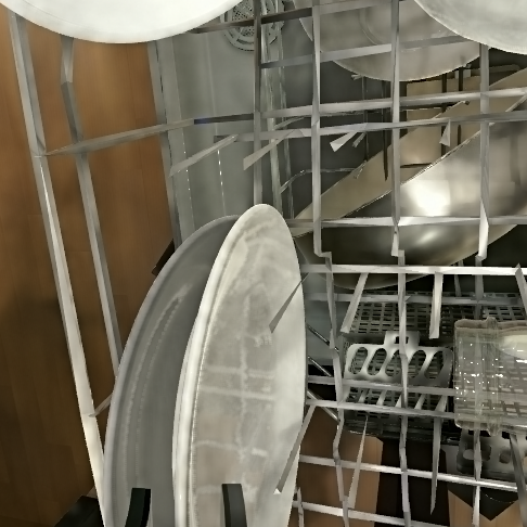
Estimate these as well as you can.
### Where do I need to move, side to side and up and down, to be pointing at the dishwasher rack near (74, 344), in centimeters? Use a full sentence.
Centering the claw on the dishwasher rack near (74, 344) means moving it 5 centimeters left and 5 centimeters up.

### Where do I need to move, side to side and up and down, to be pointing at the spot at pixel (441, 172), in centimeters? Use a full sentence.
Centering the claw on the spot at pixel (441, 172) means moving it 17 centimeters right and 13 centimeters up.

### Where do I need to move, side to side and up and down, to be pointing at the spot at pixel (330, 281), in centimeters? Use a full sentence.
Centering the claw on the spot at pixel (330, 281) means moving it 8 centimeters right and 6 centimeters up.

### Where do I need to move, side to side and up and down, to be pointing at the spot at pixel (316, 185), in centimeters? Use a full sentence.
Centering the claw on the spot at pixel (316, 185) means moving it 7 centimeters right and 12 centimeters up.

